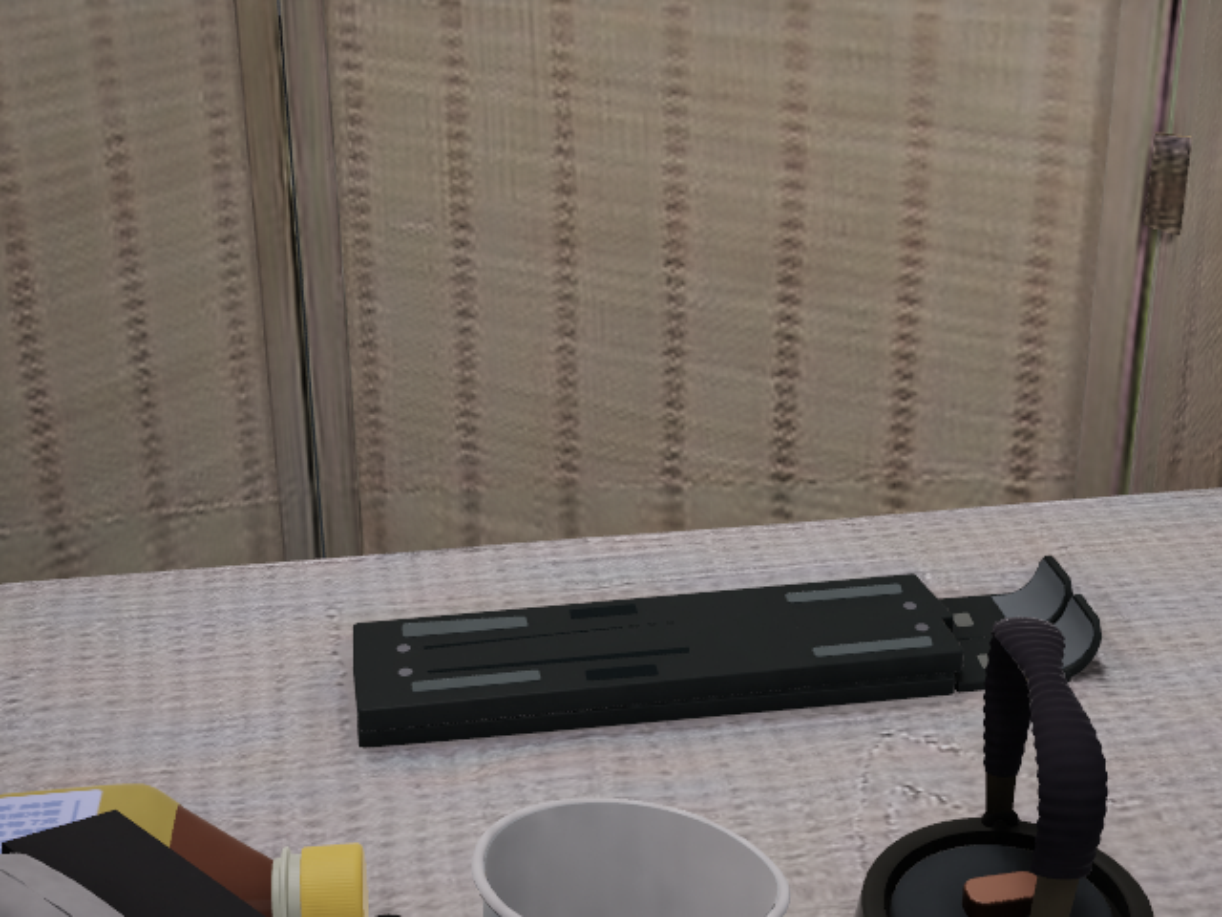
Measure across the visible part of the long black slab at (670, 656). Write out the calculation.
Physical size ≈ 27.8 cm
Edge pixels: (355, 687), (1097, 616)
Size in pixels = √((1097 − 355)² + (687 − 616)²) = 745 px
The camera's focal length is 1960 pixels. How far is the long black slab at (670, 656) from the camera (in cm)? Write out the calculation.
Distance from the camera = focal length × physical size ÷ size in pixels = 1960 × 27.8 ÷ 745 = 73.1 cm
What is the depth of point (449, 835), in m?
0.643
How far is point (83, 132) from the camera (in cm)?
100.1
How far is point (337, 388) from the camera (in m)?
1.161
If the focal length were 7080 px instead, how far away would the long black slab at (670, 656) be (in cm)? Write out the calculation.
Distance from the camera = focal length × physical size ÷ size in pixels = 7080 × 27.8 ÷ 745 = 264.2 cm
